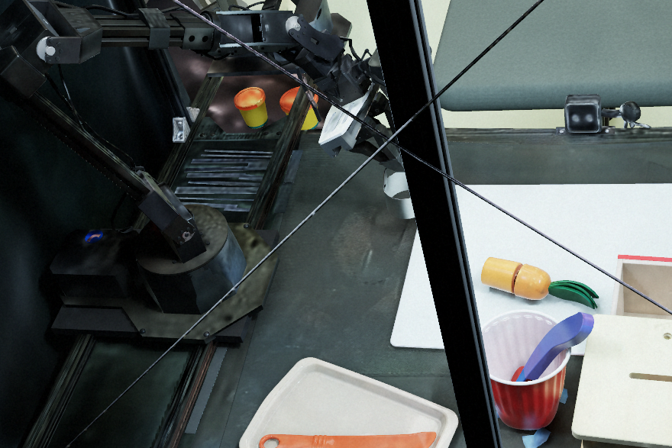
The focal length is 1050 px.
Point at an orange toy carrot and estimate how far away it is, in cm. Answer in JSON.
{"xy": [539, 281], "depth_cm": 122.6}
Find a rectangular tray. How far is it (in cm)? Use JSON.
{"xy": [344, 394], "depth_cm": 122.9}
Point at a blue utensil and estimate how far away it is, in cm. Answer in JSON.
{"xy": [579, 326], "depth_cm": 102.2}
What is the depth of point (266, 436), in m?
1.205
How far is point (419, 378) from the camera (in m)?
1.222
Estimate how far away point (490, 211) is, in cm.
137.4
